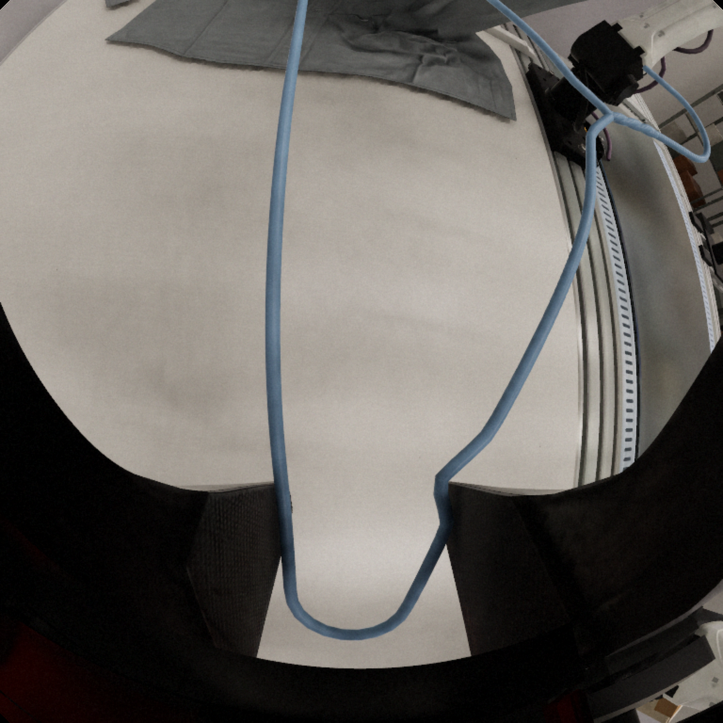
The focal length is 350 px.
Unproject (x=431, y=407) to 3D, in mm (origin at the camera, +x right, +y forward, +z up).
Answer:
(47, 231, -31)

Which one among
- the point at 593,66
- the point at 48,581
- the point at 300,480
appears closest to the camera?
the point at 48,581

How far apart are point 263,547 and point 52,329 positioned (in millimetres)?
206

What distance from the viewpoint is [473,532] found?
76 millimetres

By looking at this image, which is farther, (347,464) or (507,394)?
(347,464)

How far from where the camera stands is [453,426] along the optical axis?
234mm

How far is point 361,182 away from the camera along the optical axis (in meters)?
0.240

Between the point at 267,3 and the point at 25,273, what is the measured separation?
15.44 inches

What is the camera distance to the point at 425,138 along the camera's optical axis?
266mm

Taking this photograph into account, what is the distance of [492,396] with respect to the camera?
24.7 centimetres

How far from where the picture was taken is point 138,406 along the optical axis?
0.177 meters

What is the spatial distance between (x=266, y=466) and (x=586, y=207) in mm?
203

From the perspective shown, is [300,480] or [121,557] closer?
[121,557]

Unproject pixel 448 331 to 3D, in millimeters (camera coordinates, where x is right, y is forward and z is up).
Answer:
(62, 243, 21)

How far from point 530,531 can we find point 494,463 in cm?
21.0

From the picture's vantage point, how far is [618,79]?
0.738 ft

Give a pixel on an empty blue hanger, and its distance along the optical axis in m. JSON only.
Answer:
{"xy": [273, 410], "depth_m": 0.091}

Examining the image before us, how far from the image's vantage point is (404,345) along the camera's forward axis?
0.231 m
